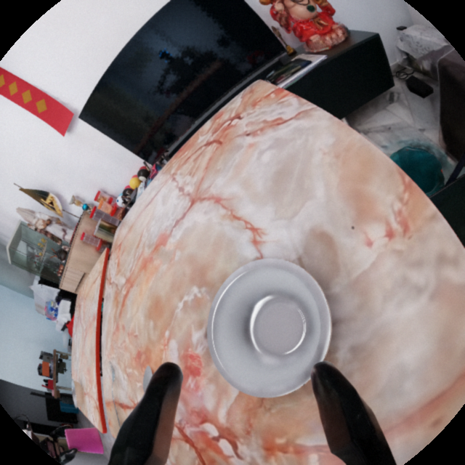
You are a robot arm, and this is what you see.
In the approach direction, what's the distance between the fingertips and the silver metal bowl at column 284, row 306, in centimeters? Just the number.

9.4

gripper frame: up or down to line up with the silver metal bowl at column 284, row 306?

down

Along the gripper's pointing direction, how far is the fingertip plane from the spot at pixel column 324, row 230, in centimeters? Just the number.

11.9

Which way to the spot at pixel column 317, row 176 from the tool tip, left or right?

right

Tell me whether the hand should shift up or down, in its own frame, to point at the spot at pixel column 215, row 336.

down

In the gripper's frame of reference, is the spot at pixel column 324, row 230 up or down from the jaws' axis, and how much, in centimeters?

up 4.9

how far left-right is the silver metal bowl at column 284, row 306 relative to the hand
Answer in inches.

right 1.8

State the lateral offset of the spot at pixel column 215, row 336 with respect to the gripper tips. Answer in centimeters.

left 2.6

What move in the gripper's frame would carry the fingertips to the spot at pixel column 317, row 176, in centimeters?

right 9.6, then up 10.6, then forward 16.7

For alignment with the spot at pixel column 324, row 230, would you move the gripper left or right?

right

